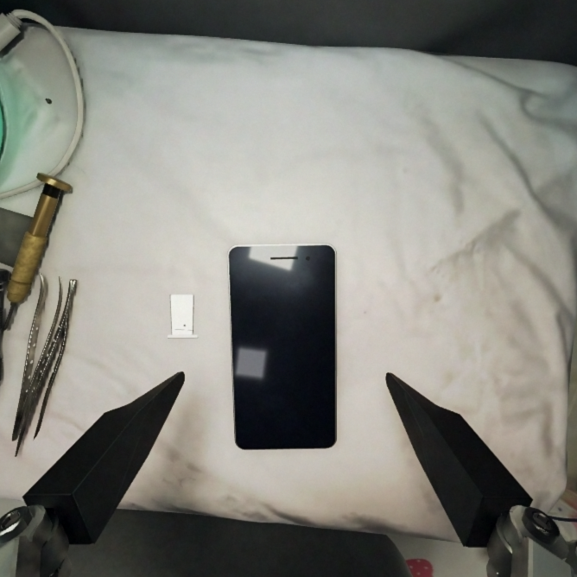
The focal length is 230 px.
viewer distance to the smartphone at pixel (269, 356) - 16 centimetres.
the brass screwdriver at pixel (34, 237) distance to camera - 16 centimetres.
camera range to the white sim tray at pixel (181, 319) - 17 centimetres.
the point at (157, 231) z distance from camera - 17 centimetres.
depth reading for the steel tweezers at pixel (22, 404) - 17 centimetres.
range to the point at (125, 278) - 17 centimetres.
